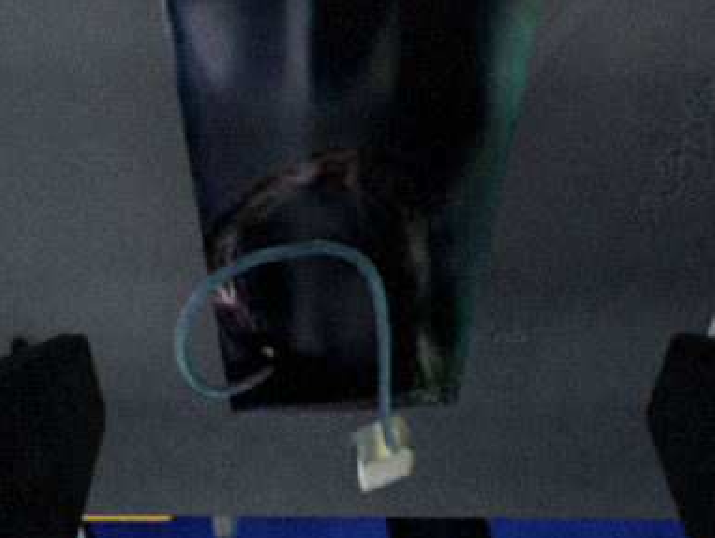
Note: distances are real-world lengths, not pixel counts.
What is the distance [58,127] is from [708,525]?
186 mm

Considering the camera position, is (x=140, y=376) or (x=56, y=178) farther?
(x=140, y=376)

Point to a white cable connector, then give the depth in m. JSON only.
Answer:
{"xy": [378, 443], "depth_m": 0.126}

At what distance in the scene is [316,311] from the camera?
125 mm

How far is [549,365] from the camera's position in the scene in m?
0.231

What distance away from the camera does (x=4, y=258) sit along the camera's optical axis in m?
0.199

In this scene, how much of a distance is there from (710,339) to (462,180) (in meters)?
0.053

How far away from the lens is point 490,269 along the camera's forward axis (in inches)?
8.26

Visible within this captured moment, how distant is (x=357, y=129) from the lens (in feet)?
0.352

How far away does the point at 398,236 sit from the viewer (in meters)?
0.118

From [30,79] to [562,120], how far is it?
0.158 m

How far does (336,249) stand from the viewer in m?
0.092

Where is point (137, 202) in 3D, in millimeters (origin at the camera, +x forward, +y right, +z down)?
(192, -72, -21)

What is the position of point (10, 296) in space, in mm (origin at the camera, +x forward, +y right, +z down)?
(206, -123, 10)

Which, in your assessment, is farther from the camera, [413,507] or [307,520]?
[307,520]

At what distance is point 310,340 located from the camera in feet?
0.422

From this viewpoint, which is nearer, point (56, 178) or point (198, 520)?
point (56, 178)

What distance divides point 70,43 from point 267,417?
0.149 meters
